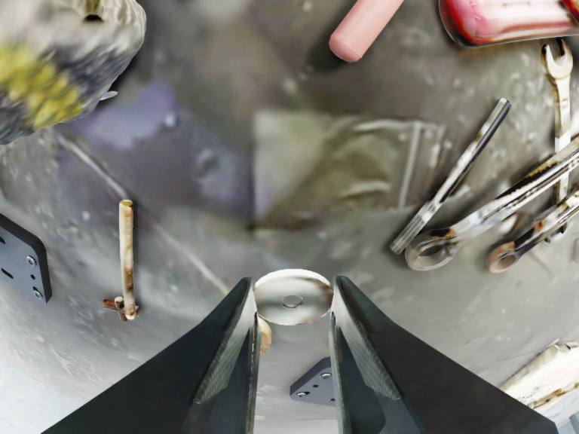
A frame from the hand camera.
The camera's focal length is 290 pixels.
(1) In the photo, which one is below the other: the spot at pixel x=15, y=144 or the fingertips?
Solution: the fingertips
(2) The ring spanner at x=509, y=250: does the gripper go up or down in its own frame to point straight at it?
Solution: down
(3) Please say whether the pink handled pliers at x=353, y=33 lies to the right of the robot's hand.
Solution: yes
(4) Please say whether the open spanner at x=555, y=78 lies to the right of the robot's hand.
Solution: yes
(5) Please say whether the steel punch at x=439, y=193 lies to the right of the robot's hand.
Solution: yes
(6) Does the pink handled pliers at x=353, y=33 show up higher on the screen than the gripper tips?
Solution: yes
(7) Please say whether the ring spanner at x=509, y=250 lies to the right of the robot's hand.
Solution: yes
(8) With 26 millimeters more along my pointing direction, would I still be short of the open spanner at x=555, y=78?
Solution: yes
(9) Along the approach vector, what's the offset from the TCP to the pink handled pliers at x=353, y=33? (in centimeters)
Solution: 3.3
